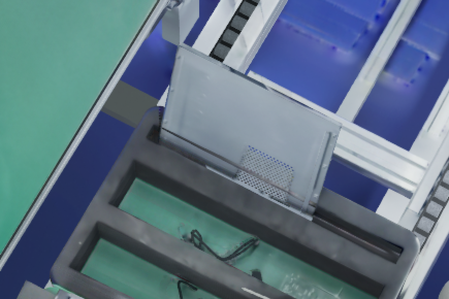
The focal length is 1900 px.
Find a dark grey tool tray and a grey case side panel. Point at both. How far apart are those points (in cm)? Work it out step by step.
Dark grey tool tray: at (334, 246), depth ≈ 354.2 cm
Grey case side panel: at (256, 111), depth ≈ 345.4 cm
Offset in the image plane ≈ 28.7 cm
Depth offset = 354.2 - 345.4 = 8.8 cm
Total distance = √(offset in the image plane² + depth offset²) = √(28.7² + 8.8²) = 30.0 cm
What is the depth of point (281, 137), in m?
3.475
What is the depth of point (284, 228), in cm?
354.8
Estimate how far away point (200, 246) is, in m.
3.610
